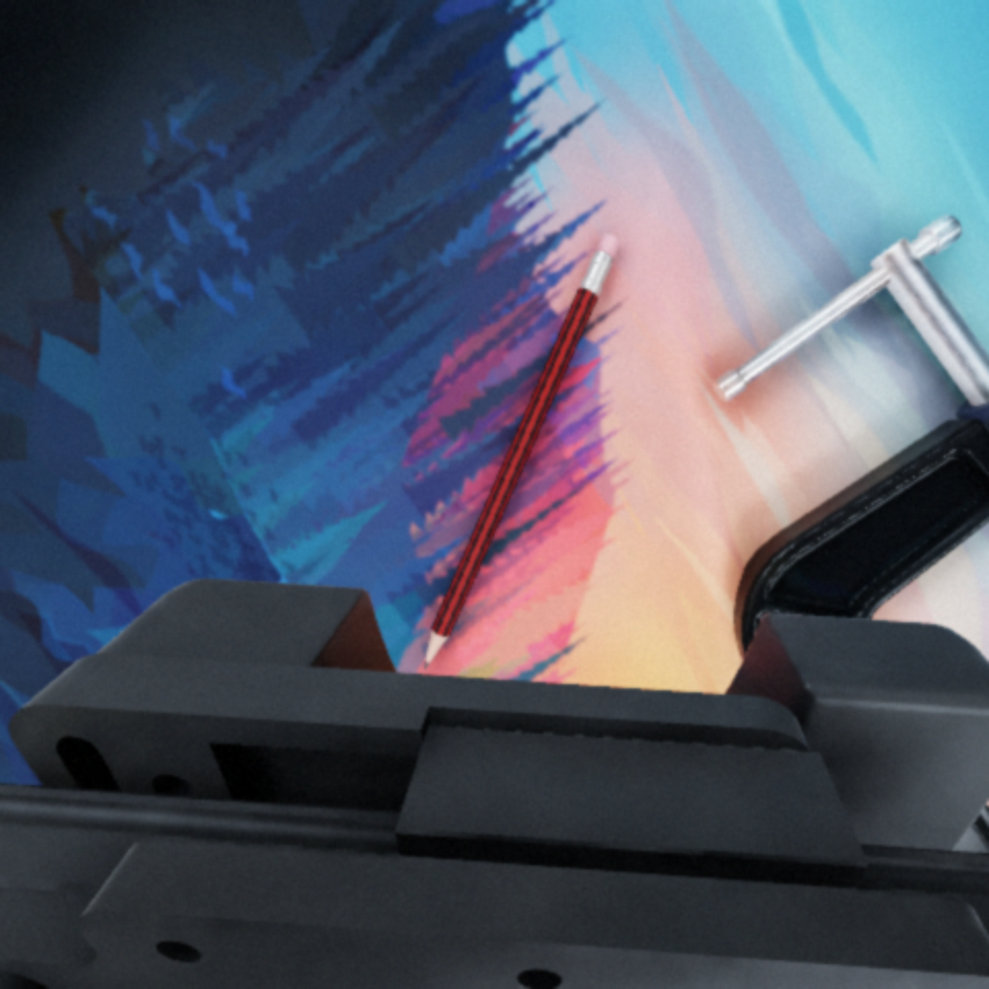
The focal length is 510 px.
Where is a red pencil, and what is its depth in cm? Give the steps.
Position in the image: (606, 246)
Endpoints: (425, 669), (613, 235)
Apparent size = sqrt((613 - 425)^2 + (669 - 235)^2) = 473 px
Physical size ≈ 18.8 cm
Distance from the camera = focal length * physical size / apparent size = 510 * 18.8 / 473 = 20.3 cm
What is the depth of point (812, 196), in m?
0.20
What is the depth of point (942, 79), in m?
0.19
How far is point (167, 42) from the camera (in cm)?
20.1
